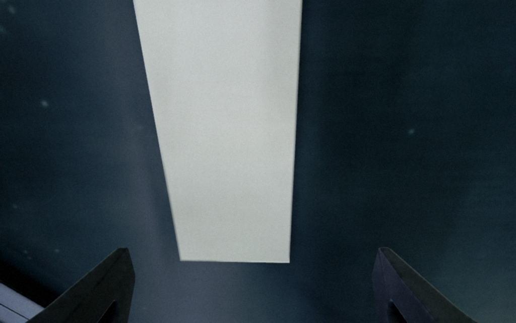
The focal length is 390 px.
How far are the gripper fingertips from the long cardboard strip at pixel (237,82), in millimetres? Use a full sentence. Measured at the fingertips, my distance to the long cardboard strip at pixel (237,82) is 59 mm.
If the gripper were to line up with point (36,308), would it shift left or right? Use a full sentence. Aligning the TCP with point (36,308) requires a shift to the left.
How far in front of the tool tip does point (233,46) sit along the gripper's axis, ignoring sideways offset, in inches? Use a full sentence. The approach depth from the fingertips to point (233,46) is about 1.7 in.
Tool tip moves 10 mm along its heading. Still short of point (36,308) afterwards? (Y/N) Y.
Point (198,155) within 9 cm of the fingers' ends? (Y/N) Y.
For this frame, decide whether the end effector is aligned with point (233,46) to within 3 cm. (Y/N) N.
